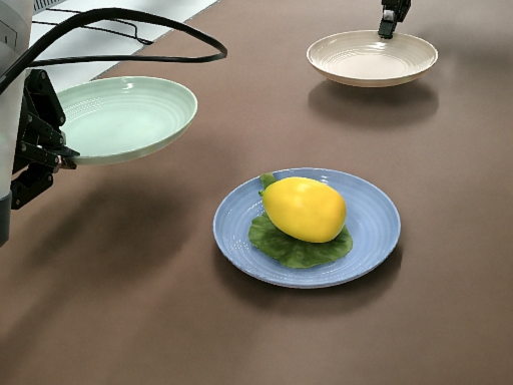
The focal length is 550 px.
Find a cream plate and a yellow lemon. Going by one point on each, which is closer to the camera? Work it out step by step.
Cream plate: at (371, 70), depth: about 85.9 cm
Yellow lemon: at (299, 205), depth: about 55.2 cm
Comparison: 55.2 < 85.9
Closer to the camera: yellow lemon
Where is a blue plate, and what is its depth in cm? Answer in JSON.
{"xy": [370, 222], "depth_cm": 61.0}
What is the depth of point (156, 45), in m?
1.131
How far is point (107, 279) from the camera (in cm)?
57.3
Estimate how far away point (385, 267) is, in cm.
56.2
